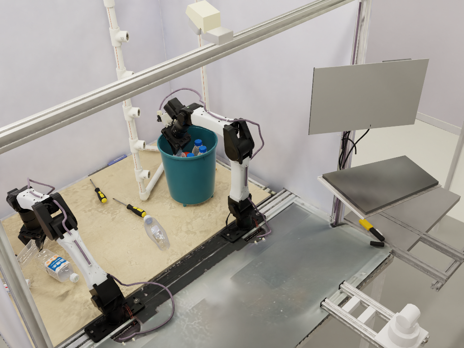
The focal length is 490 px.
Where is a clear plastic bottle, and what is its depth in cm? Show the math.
Location: (57, 268)
Opposite edges: (49, 274), (60, 256)
Size in pixels = sqrt((60 - 49)^2 + (274 - 256)^2) = 21 px
Actual size: about 7.4 cm
Distance = focal length * actual size / size in pixels = 490 * 7.4 / 21 = 172.7 cm
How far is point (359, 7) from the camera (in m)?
1.445
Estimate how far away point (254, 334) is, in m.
1.567
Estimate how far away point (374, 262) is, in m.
1.794
